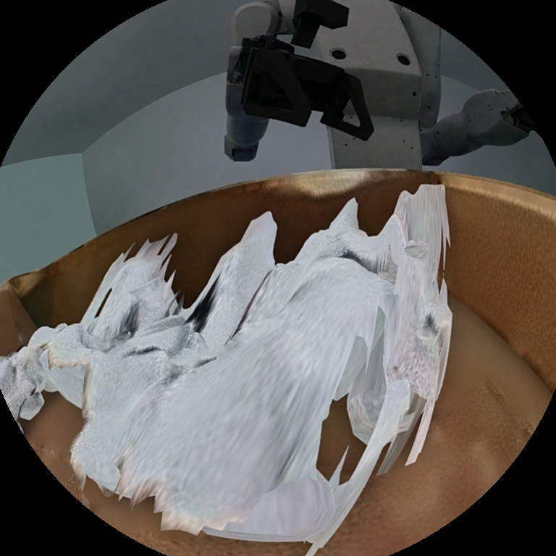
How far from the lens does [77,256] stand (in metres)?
0.096

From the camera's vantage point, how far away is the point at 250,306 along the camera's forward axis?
62 millimetres

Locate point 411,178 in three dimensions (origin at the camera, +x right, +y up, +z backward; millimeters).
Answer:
(79, 59, -94)

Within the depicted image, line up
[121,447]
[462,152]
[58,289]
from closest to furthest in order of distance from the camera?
[121,447] → [58,289] → [462,152]

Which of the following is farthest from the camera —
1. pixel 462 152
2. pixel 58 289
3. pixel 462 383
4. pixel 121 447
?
pixel 462 152

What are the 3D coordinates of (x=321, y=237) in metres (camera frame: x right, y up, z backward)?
(0.019, 0.018, -0.089)

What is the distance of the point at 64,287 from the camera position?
9.9 centimetres

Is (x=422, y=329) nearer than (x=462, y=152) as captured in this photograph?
Yes

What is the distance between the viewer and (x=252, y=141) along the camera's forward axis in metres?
0.436

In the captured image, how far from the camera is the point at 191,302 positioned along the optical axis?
0.370ft

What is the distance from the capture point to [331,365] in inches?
1.27

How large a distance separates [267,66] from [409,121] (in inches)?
13.38

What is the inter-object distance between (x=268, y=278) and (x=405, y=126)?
1.417ft

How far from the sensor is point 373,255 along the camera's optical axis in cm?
6.4

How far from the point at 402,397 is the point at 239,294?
67mm

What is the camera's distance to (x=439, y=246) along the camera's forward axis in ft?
0.236

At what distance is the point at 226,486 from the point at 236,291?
0.069 metres

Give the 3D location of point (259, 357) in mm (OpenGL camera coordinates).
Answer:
(-3, -15, -36)

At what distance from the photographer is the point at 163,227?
0.331 feet

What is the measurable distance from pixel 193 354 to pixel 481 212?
0.144 meters

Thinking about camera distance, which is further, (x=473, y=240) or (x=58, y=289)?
(x=58, y=289)

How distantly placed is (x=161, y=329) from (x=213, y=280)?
0.105ft

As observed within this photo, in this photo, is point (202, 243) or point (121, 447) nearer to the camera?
point (121, 447)
